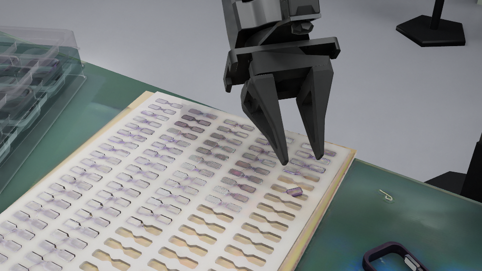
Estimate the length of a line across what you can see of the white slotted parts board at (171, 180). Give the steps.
Actual span ≈ 29.3 cm
Endpoints: (39, 180), (342, 180)
Apparent span = 342 - 39 = 303 px
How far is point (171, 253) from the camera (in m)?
0.434
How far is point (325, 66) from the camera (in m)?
0.461
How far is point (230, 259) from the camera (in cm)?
42.4
